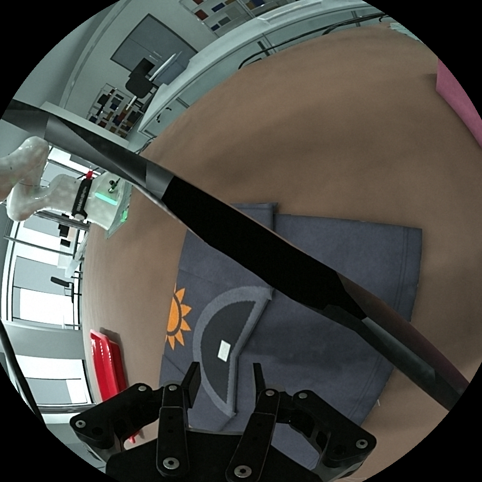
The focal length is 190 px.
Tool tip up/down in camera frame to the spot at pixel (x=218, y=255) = up
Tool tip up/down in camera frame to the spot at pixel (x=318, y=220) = up
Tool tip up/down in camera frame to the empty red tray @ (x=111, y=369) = down
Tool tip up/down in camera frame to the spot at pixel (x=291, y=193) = up
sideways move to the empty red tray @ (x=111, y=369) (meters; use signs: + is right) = -0.293
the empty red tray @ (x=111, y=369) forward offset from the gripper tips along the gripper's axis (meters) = 0.181
